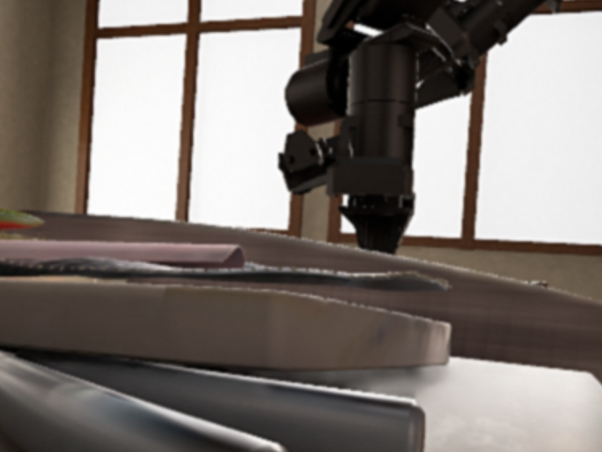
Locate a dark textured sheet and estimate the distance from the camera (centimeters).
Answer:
[282, 275], 15.2 centimeters

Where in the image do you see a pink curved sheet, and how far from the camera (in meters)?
(53, 250), 0.183 meters

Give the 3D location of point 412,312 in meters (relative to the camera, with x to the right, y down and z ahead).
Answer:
(0.057, 0.045, 0.327)

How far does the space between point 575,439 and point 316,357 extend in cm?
7.6

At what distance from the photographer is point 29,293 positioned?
144 mm

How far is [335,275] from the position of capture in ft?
0.48

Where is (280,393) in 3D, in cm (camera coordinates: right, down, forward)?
(-0.4, 3.2, 11.8)

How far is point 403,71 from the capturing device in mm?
528

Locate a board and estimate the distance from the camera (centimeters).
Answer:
(258, 332), 12.5 centimeters

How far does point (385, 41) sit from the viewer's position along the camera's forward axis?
52.6 cm

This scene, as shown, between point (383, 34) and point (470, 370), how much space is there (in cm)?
34.1

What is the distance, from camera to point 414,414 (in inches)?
4.34

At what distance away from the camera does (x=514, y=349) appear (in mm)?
311

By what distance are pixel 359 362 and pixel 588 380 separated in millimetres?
146

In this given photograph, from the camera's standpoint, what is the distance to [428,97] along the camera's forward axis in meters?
0.87

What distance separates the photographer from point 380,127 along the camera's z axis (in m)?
0.52
